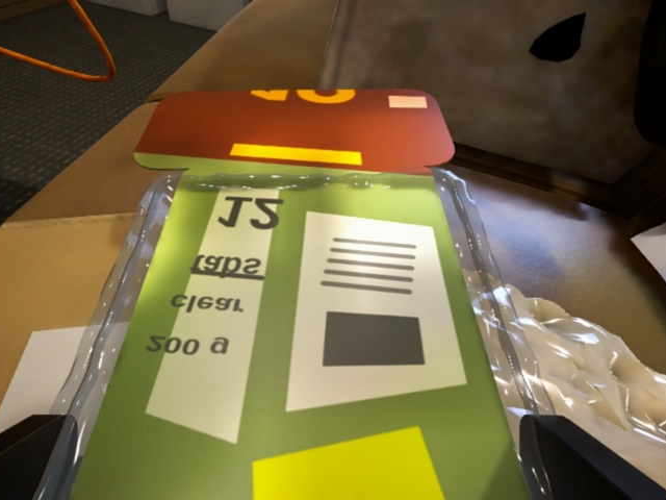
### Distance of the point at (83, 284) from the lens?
~113mm

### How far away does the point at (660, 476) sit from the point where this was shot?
~115mm

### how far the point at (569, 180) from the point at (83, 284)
~410mm

